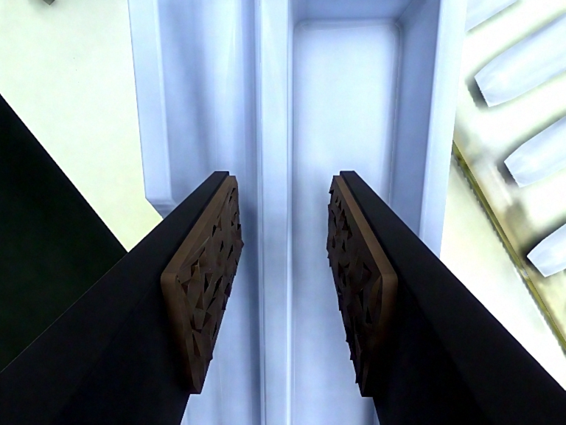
The picture puts pixel x=521, y=66 at a depth of 20.5 centimetres.
The picture puts pixel x=514, y=220 at a depth of 25.4 centimetres.
The picture puts pixel x=239, y=296 at a depth of 11.6 centimetres.
The picture puts pixel x=164, y=175 at a depth of 8.3 centimetres.
The picture puts pixel x=12, y=75 at a depth of 25.3 centimetres.
The picture puts pixel x=1, y=314 at a depth of 109.9 centimetres.
The picture puts pixel x=35, y=263 at a depth of 106.1 centimetres.
The estimated distance from pixel x=164, y=175 to pixel x=239, y=296 is 5.9 centimetres.
